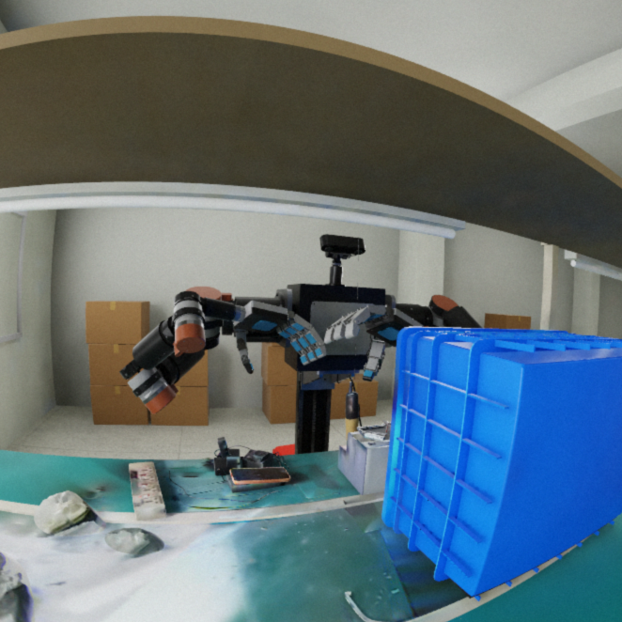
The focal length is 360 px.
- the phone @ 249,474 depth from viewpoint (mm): 908
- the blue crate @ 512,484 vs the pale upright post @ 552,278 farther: pale upright post
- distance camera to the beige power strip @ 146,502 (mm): 710
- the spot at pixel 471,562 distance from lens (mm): 456
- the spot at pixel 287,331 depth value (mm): 1022
